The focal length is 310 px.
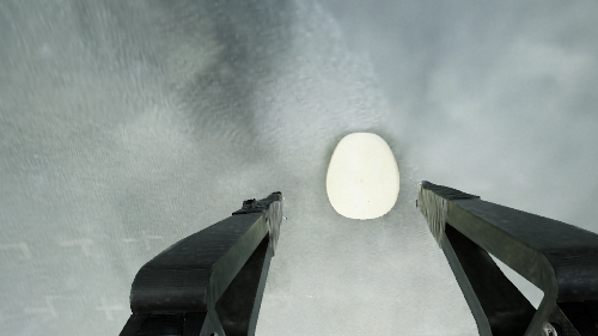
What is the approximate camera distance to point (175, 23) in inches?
5.66

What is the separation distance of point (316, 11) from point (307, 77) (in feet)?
0.095

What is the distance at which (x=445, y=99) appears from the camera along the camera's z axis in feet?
0.488

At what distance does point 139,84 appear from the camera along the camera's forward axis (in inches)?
6.10

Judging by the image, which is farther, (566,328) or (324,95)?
(324,95)

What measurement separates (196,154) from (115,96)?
4.9 cm

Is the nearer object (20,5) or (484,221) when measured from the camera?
(484,221)

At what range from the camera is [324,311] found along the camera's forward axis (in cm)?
20.0

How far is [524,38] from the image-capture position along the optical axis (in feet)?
0.450

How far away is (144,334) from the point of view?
0.070m

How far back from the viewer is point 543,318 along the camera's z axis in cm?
7.1

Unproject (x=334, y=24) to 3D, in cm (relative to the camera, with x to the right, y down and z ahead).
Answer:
(1.6, -6.6, 14.0)

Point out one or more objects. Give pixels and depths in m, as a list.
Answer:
- small pale food morsel (357,170): 0.158 m

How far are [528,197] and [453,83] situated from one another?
0.257 feet

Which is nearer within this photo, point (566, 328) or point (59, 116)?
point (566, 328)

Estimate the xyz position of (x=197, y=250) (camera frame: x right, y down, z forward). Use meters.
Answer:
(-0.028, 0.023, 0.087)

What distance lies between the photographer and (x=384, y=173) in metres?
0.153

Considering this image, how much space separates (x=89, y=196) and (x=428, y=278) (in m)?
0.208
